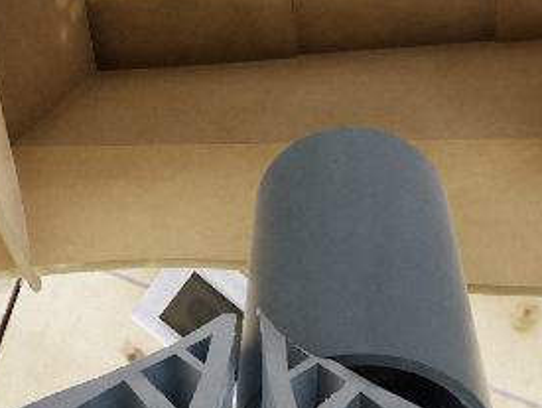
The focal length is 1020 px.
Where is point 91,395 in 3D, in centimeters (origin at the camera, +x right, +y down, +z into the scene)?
(-1.5, 1.6, 8.8)

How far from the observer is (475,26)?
27.5cm

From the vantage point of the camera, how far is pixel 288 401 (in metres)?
0.089

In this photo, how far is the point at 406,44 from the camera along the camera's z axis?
0.915 feet

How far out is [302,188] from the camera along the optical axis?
0.133 meters

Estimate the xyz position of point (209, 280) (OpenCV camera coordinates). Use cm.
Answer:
(-1.9, 2.3, 31.3)

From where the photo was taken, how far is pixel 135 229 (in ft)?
0.629

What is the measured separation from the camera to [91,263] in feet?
0.597

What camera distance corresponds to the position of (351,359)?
0.103 metres

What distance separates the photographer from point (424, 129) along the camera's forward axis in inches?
9.04

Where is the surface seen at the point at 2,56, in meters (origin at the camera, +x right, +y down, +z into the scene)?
(-0.061, -0.033, 0.226)

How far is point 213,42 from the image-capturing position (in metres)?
0.281
